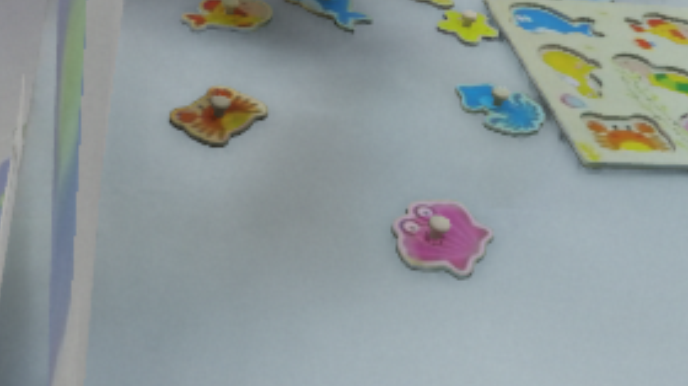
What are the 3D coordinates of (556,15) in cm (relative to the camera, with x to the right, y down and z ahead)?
(17.2, -14.4, 75.7)

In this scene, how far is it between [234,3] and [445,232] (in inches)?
10.28

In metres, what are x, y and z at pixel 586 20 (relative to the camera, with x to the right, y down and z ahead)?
(0.196, -0.140, 0.757)

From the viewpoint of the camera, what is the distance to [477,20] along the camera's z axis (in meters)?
0.727

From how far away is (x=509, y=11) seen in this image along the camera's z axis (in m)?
0.750

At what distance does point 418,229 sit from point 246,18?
0.796 ft

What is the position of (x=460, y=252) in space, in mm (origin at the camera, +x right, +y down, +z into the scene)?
(63, 32, 506)

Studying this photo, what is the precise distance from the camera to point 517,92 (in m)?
0.651

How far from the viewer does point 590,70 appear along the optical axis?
2.278 ft

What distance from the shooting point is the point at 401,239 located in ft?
1.659

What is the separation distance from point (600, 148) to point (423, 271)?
181mm

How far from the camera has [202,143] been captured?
0.548 meters

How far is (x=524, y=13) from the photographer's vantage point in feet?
2.465

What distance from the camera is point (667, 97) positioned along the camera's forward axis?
0.674 meters

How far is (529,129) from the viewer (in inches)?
24.24
